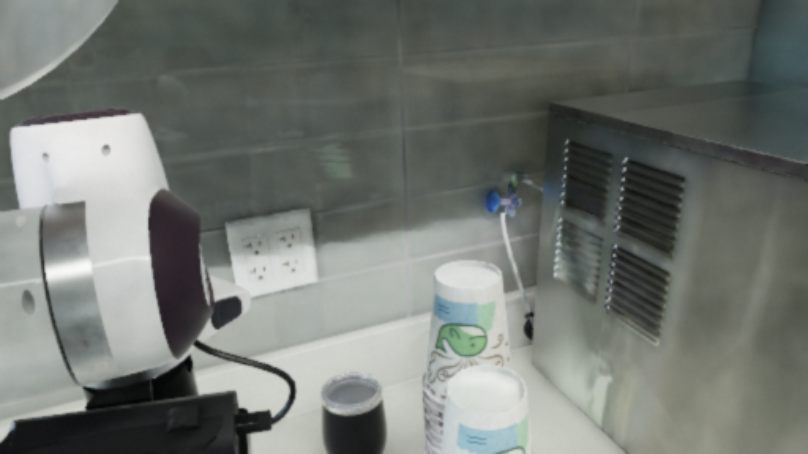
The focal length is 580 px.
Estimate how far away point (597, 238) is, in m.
0.79
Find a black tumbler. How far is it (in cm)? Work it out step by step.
Location: (344, 434)
Edges: (321, 424), (386, 424)
Span in the image = 386 - 321 = 65 px
Physical span: about 8.3 cm
Distance = focal length * physical span / span in the image = 580 * 8.3 / 65 = 74.1 cm
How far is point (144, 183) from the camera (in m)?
0.33
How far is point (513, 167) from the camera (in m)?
0.93
